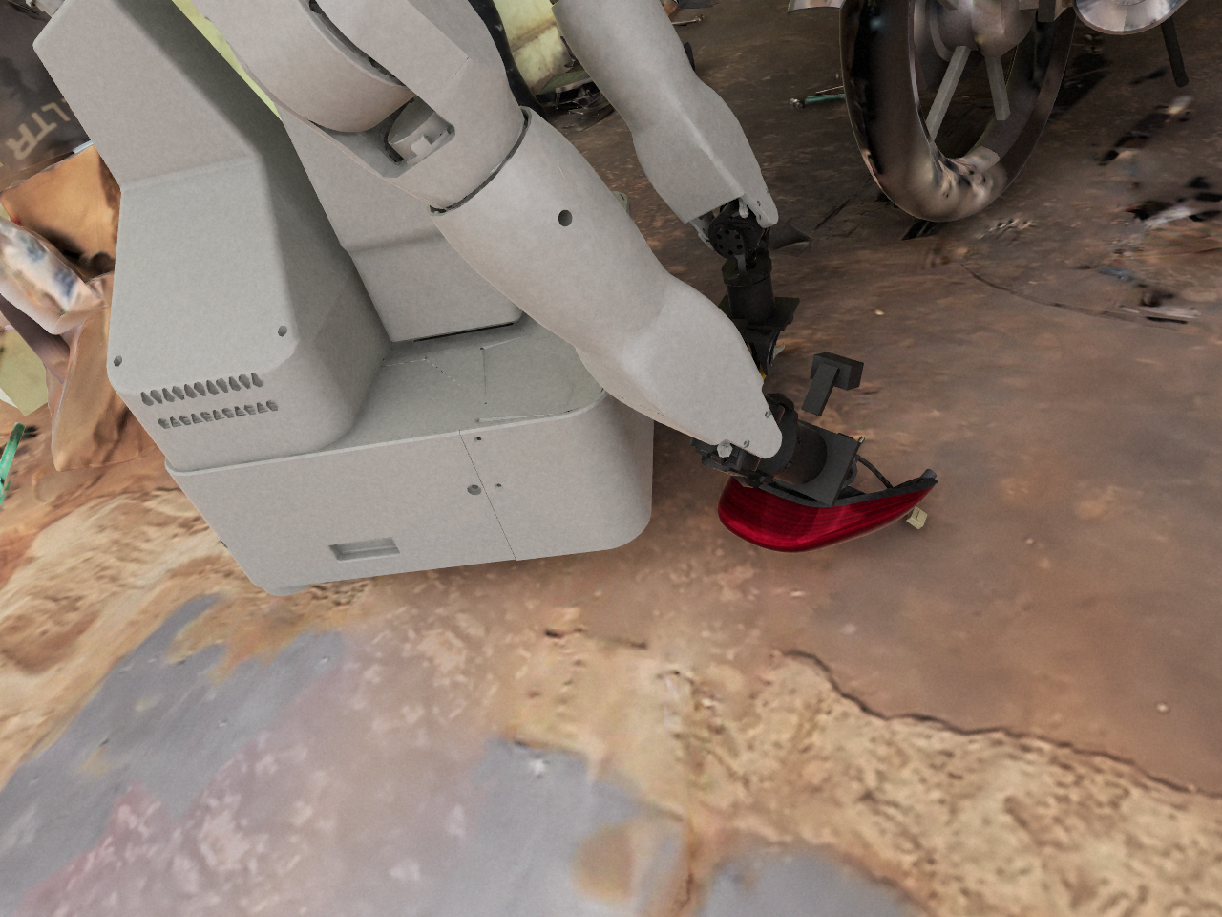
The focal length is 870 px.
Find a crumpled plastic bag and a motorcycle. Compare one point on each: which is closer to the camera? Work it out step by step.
Crumpled plastic bag: at (28, 275), depth ≈ 129.1 cm
Motorcycle: at (897, 140), depth ≈ 114.5 cm
Comparison: 114.5 < 129.1
Answer: motorcycle
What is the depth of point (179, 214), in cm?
88.6
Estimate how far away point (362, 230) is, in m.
0.88
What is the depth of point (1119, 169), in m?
1.42
